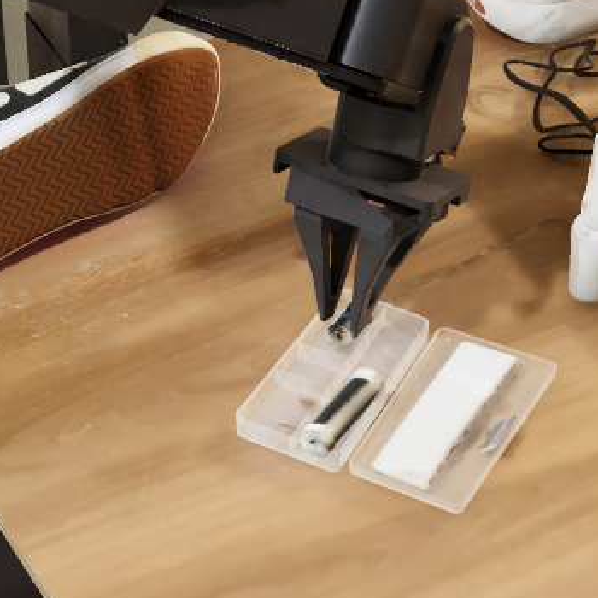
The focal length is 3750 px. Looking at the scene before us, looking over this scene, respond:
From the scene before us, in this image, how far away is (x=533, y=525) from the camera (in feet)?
6.92

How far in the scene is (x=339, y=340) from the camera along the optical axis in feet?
7.27

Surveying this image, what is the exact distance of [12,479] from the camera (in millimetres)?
2142

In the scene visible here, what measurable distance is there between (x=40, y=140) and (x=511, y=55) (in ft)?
1.16

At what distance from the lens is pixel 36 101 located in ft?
7.40

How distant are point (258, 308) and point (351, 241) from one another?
0.252 ft

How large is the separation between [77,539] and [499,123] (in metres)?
0.44

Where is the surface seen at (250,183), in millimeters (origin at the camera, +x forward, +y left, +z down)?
(2336, 30, -72)

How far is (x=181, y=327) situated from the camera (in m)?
2.24

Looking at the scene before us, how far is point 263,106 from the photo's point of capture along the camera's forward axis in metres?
2.39

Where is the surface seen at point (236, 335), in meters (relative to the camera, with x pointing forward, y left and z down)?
(2.231, 0.037, 0.022)

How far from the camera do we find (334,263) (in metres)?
2.21

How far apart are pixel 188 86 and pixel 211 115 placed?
0.04 metres

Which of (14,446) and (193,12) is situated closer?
(193,12)

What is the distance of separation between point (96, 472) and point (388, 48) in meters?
0.30

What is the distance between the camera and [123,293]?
7.417 feet

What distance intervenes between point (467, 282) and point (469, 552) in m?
0.23

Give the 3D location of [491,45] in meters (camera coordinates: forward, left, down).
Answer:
(2.438, -0.124, -0.164)

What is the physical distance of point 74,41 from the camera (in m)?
2.67
